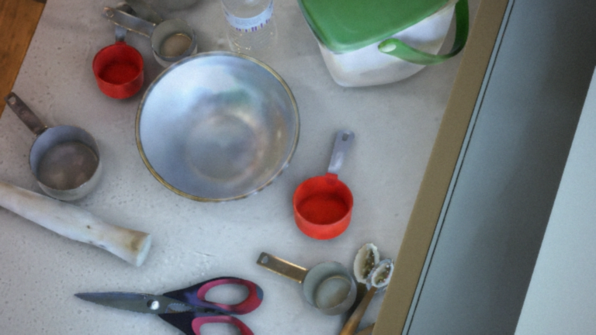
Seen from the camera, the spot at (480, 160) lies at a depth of 1.63 meters.
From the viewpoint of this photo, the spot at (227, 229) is 2.81 meters away.
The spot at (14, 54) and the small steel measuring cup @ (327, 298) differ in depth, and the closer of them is the small steel measuring cup @ (327, 298).
